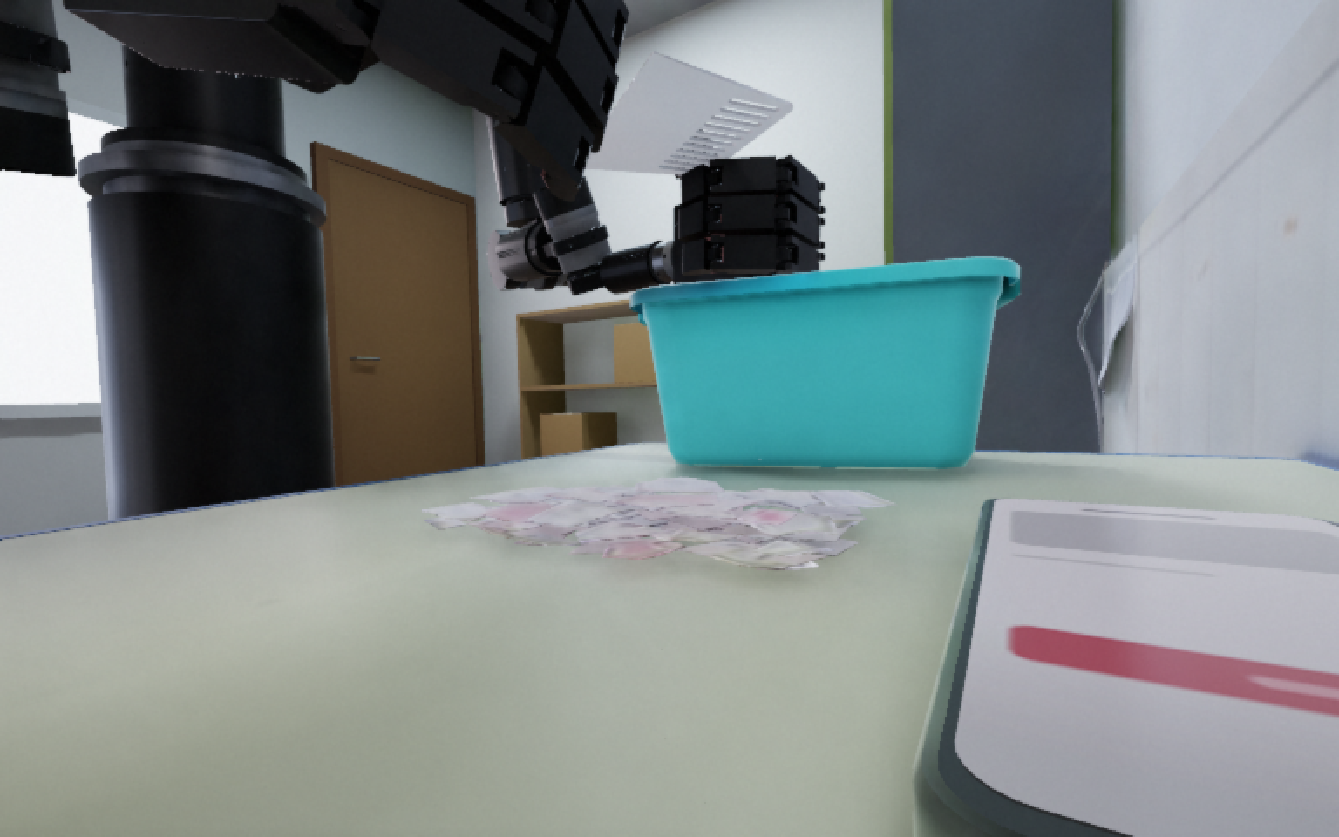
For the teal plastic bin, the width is 10.9 cm.
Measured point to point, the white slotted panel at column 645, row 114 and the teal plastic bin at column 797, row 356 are 22.0 cm apart.
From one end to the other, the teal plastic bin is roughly 17.9 cm.
